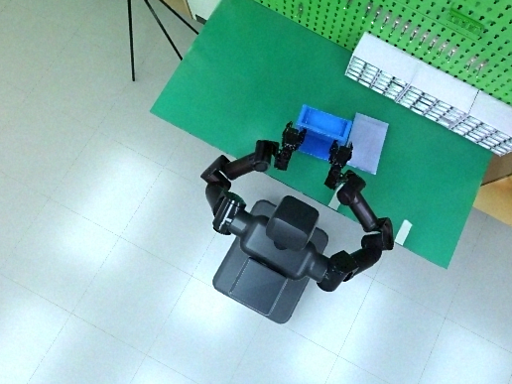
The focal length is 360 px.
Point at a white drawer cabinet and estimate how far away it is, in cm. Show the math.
Position in the image: (455, 97)
Edge pixels: (410, 82), (469, 112)
Size in the image = sqrt((469 - 410)^2 + (112 - 82)^2) = 66 px
Real size: about 33.1 cm
Depth = focal length * real size / size in the image = 360 * 33.1 / 66 = 180.5 cm
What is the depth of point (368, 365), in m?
2.598
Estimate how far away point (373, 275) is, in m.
2.721
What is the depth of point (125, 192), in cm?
271.6
